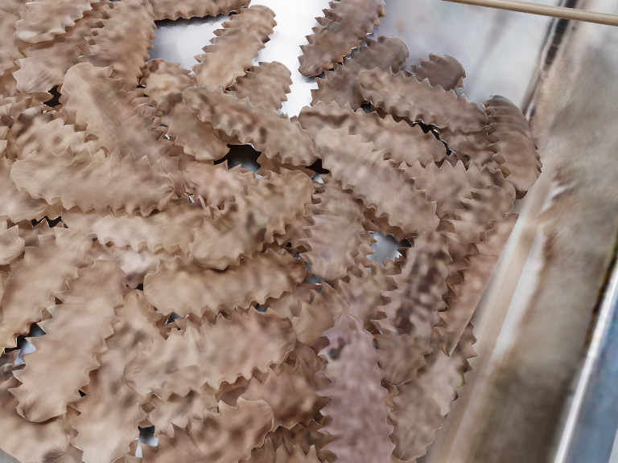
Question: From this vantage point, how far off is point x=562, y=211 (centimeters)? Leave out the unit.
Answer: 15

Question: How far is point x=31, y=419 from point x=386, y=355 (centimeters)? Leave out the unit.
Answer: 9

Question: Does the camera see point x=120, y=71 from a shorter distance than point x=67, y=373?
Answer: no

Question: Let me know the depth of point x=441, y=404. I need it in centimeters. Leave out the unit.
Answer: 14

